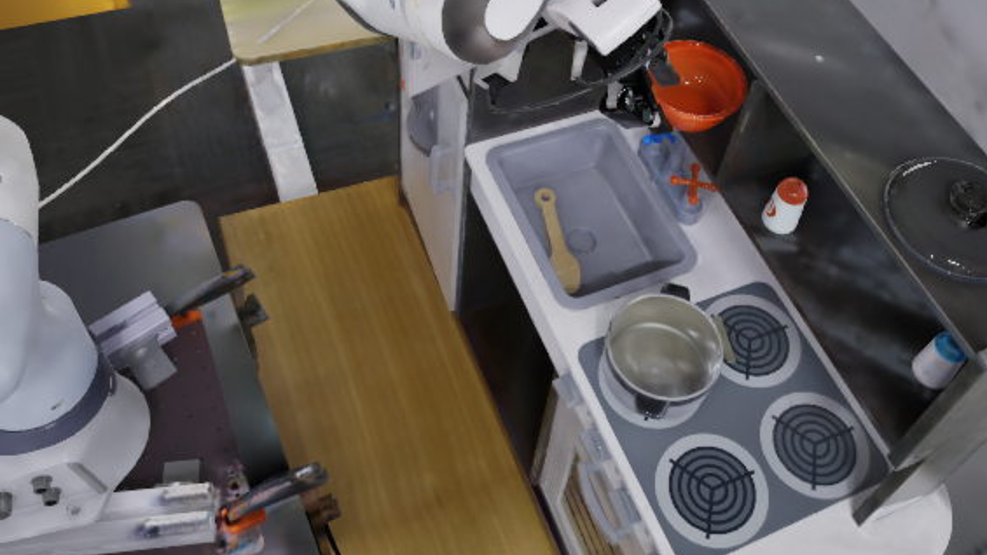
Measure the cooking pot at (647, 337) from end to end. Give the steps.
True size ≈ 12.9 cm
Endpoints: (623, 305), (698, 405)
Size in the image = sqrt((698 - 623)^2 + (405 - 305)^2) = 125 px
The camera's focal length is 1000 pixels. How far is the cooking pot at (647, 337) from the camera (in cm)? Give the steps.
Distance = focal length * true size / size in the image = 1000 * 12.9 / 125 = 103.2 cm
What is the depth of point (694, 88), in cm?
109.0
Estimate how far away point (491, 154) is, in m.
1.272
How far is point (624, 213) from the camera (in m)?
1.325
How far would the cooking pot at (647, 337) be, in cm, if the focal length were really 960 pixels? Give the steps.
Distance = focal length * true size / size in the image = 960 * 12.9 / 125 = 99.1 cm
